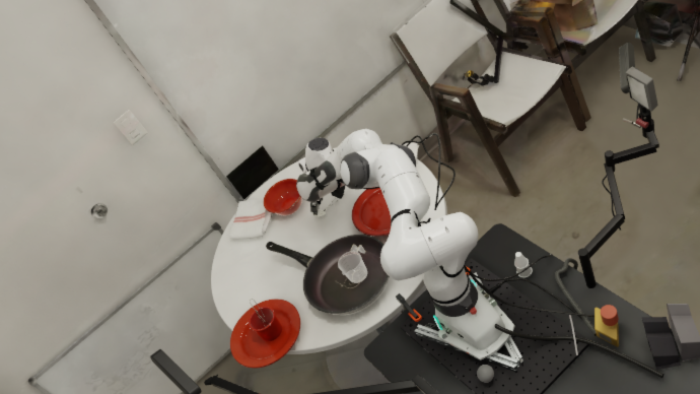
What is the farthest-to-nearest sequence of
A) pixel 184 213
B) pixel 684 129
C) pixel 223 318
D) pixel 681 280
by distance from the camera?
pixel 684 129, pixel 184 213, pixel 681 280, pixel 223 318

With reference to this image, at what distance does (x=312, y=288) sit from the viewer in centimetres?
250.4

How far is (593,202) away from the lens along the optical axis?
3230 millimetres

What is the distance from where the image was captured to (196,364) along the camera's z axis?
3.385 m

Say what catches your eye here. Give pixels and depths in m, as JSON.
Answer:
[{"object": "white striped towel", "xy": [247, 224], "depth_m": 2.852}, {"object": "black container", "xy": [659, 333], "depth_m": 1.854}, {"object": "grey block", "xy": [686, 330], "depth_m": 1.794}, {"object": "armchair", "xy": [443, 45], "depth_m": 3.421}]

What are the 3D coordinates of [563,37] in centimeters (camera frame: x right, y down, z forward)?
(96.7, -72.4, 334.7)

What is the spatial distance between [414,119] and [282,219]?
3.694 ft

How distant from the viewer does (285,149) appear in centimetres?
325.7

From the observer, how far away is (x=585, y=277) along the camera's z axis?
201.8 cm

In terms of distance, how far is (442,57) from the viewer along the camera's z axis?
343.1 centimetres

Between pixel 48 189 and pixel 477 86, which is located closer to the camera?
pixel 48 189

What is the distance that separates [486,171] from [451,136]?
338mm

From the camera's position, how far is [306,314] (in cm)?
247.5

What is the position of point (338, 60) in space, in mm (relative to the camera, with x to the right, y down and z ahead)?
(-51, -593, 3221)

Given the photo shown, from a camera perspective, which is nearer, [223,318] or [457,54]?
[223,318]

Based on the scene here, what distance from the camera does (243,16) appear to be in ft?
9.398

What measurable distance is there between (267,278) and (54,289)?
35.13 inches

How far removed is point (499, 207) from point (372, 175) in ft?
5.062
